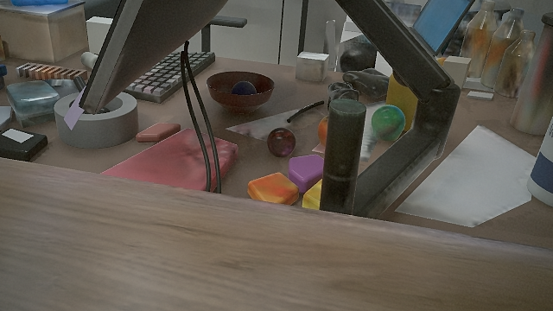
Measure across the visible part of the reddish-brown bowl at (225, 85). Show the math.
Physical size ≈ 11.3 cm
Edge pixels: (208, 89), (271, 95)
Size in the image = sqrt((271 - 208)^2 + (95 - 89)^2) = 63 px
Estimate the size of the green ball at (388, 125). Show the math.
Physical size ≈ 6.0 cm
Edge pixels: (388, 105), (388, 140)
Size in the image = 140 - 105 = 35 px
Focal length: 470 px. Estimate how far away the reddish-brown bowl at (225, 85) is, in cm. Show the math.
Depth = focal length * physical size / size in the image = 470 * 11.3 / 63 = 84.3 cm
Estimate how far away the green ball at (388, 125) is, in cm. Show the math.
Depth = focal length * physical size / size in the image = 470 * 6.0 / 35 = 80.6 cm
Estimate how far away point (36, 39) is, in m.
1.02
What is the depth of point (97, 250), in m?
0.35
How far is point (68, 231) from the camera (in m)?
0.37
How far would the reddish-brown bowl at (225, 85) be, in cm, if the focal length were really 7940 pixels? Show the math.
Depth = focal length * physical size / size in the image = 7940 * 11.3 / 63 = 1424.2 cm
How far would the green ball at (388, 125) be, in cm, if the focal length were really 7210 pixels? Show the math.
Depth = focal length * physical size / size in the image = 7210 * 6.0 / 35 = 1236.0 cm
